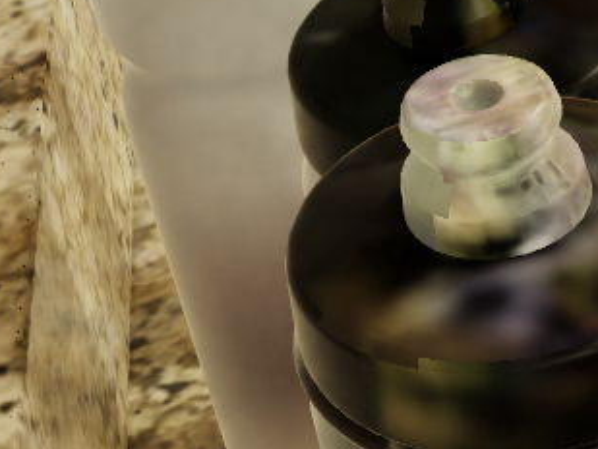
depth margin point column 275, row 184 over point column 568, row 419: 23.1 cm
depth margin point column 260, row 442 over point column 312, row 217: 26.7 cm
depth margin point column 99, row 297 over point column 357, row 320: 34.3 cm
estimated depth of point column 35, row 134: 61.5 cm
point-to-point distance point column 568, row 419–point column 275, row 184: 23.7 cm
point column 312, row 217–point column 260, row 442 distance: 27.4 cm
